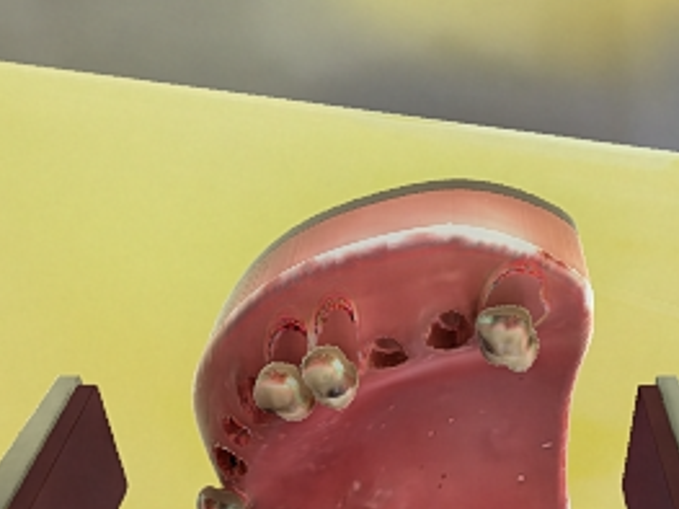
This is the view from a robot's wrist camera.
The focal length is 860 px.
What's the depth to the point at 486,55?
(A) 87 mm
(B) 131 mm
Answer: B
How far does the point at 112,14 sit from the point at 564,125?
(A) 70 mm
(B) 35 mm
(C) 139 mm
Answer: A
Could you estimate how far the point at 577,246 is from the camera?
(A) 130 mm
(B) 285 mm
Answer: A
